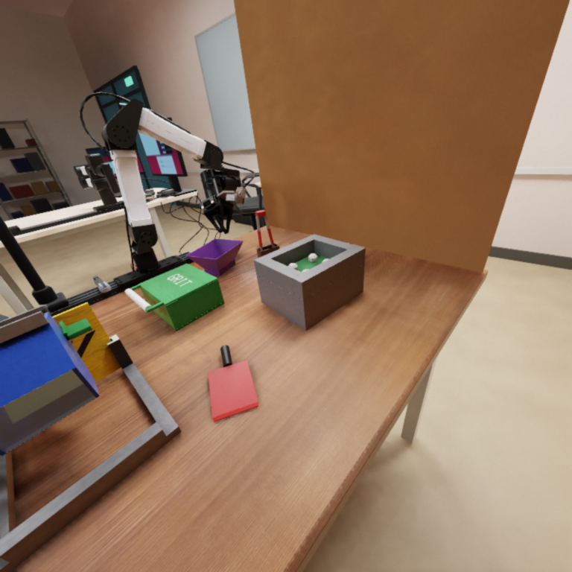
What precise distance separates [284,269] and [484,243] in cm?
48.8

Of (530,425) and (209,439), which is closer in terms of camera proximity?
(209,439)

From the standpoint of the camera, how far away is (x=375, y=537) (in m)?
0.795

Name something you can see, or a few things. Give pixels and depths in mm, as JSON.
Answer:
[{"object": "tub", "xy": [313, 291], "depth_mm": 497}, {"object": "red panel", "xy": [236, 386], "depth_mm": 421}, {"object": "machine", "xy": [43, 357], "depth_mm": 273}, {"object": "bin", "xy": [168, 297], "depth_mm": 556}, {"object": "hopper", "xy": [214, 253], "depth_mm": 838}]

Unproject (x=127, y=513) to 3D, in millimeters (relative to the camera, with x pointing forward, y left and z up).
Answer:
(296, 181, -260)

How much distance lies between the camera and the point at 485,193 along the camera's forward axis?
573mm

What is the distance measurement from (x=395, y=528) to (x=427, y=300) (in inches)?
29.97

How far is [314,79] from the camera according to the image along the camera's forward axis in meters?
0.731

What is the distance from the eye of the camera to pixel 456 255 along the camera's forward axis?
66.8 centimetres

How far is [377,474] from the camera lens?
934 millimetres

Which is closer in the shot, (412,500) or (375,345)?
(375,345)

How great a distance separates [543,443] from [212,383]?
127.6 cm

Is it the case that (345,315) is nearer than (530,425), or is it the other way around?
(345,315)

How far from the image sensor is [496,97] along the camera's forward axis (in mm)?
499

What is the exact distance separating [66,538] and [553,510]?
1261 millimetres

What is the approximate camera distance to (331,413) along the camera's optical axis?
372 millimetres

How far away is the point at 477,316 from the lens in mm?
1582

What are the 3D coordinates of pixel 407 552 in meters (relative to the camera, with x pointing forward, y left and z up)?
(0.760, -0.357, -0.782)
